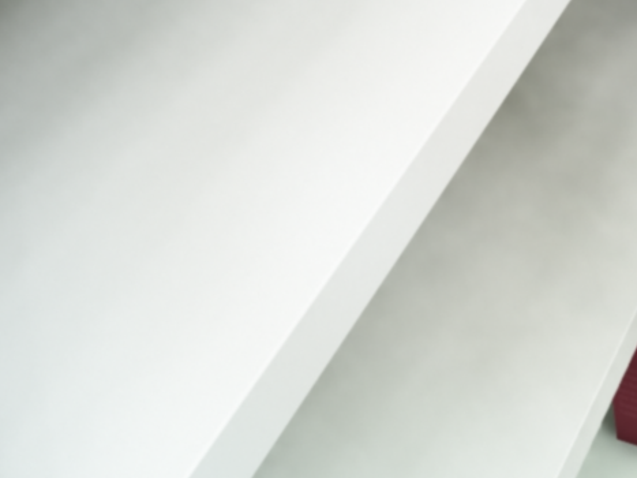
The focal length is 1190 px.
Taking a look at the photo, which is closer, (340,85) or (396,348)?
(340,85)

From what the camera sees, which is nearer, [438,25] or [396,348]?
[438,25]

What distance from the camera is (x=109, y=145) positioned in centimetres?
24.2

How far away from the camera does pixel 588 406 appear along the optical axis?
1.120ft

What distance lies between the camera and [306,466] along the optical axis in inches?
13.81

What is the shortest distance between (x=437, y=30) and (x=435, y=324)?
0.499ft

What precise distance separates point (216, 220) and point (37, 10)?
0.341 ft

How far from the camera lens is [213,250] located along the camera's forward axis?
8.31 inches

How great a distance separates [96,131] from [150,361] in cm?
6.9

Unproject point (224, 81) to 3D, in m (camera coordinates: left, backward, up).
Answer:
(0.020, -0.250, 0.033)

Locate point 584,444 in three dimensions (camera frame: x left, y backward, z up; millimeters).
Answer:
(-77, -343, -59)

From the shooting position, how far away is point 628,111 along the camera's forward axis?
43.1 centimetres

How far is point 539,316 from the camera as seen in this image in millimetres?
371

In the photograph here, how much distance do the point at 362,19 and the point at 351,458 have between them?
0.478 ft

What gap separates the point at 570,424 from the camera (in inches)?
13.33

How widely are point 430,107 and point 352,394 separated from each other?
0.16 meters

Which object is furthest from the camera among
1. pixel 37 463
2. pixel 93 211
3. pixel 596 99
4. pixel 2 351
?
pixel 596 99

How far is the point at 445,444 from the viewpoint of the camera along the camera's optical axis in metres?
0.34

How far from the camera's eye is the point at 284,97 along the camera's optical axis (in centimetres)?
24.0

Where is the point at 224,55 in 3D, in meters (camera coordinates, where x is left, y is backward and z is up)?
(0.020, -0.257, 0.040)

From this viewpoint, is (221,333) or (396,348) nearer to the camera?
(221,333)

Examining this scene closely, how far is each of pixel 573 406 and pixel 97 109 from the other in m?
0.17

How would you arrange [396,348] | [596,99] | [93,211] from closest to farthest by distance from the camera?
[93,211]
[396,348]
[596,99]
